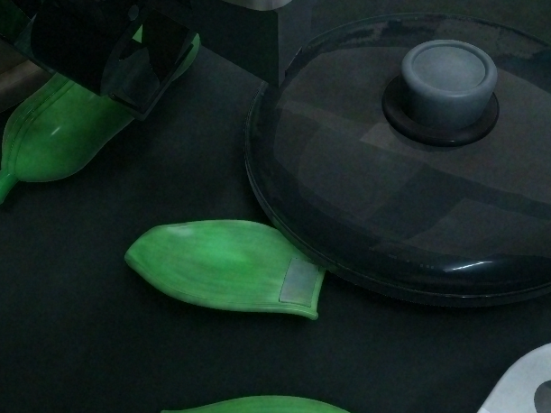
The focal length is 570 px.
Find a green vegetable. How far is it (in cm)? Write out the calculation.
Position in the image: (288, 277)
Endpoints: (126, 253), (324, 275)
Size in pixels = √((324 − 126)² + (275 − 253)²) = 199 px
Physical size ≈ 5.5 cm
Depth = focal length × physical size ÷ size in pixels = 570 × 5.5 ÷ 199 = 15.8 cm
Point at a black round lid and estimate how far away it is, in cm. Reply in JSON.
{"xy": [390, 198], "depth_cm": 14.8}
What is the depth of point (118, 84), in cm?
12.7
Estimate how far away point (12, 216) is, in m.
0.185
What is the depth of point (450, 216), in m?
0.144
